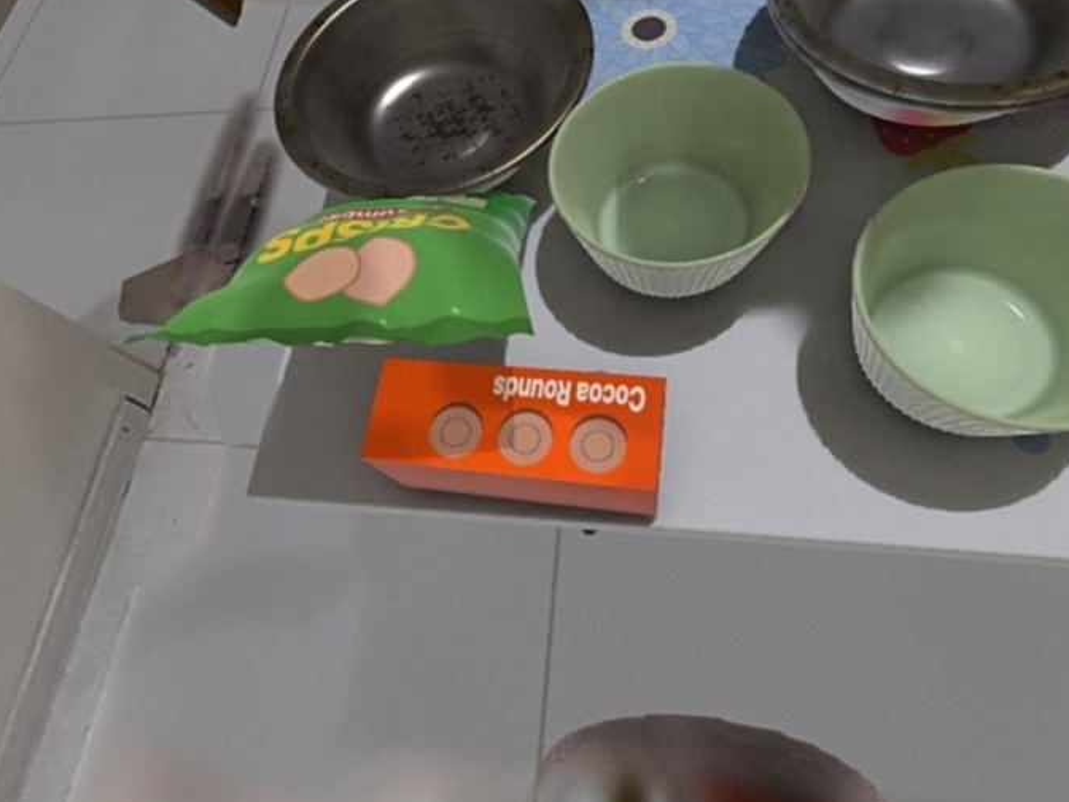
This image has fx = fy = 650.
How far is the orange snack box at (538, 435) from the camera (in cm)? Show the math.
Actual size ≈ 12.5 cm
Edge pixels: (369, 420), (661, 446)
Apparent size = √((661 − 369)² + (446 − 420)²) = 293 px
Depth = focal length × actual size / apparent size = 650 × 12.5 / 293 = 27.7 cm
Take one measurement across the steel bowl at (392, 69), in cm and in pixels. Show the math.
Actual size ≈ 18.5 cm
Edge pixels: (277, 84), (593, 66)
Apparent size = √((593 − 277)² + (84 − 66)²) = 317 px
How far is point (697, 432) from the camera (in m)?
0.315
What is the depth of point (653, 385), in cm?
27.0
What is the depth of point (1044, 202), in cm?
27.7
